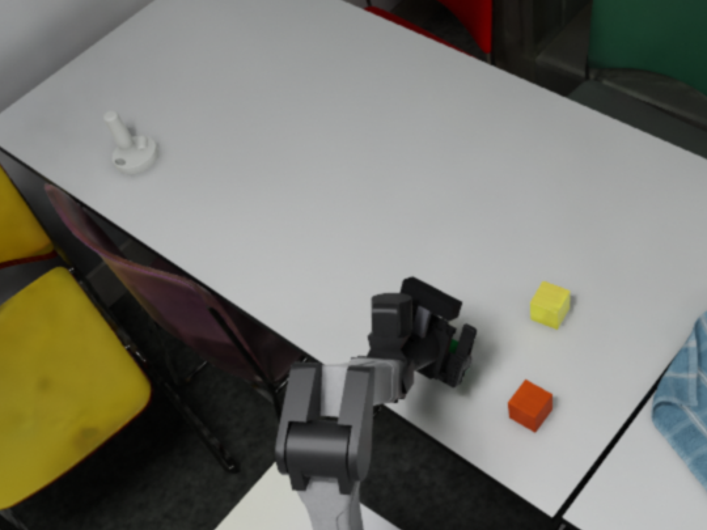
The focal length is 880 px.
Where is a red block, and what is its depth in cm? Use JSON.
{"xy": [534, 406], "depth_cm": 134.0}
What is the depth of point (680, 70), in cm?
204.1
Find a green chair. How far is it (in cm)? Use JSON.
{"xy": [689, 25], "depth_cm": 194.6}
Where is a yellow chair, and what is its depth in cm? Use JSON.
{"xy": [80, 384], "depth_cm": 180.2}
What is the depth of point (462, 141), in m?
1.73
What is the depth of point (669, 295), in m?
1.48
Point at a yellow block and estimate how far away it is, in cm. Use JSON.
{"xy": [547, 297], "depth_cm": 144.4}
